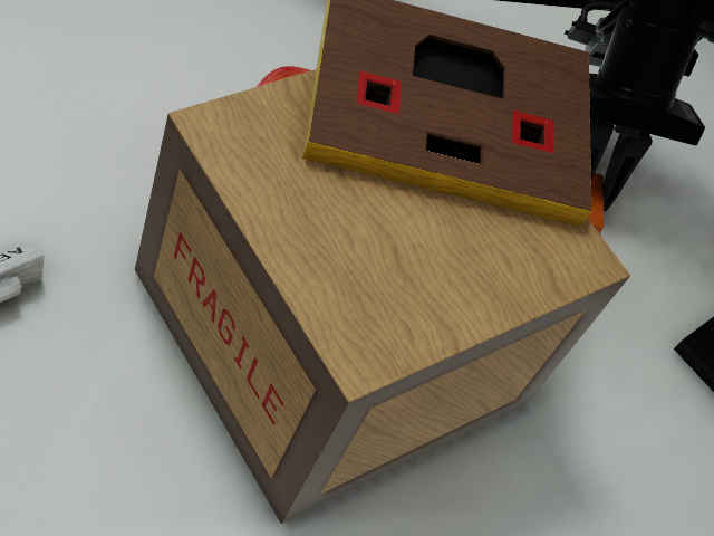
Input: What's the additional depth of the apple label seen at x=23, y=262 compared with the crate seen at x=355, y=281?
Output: 10.9 cm
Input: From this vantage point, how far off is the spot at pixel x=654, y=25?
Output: 86.7 cm
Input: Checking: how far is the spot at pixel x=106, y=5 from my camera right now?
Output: 96.4 cm
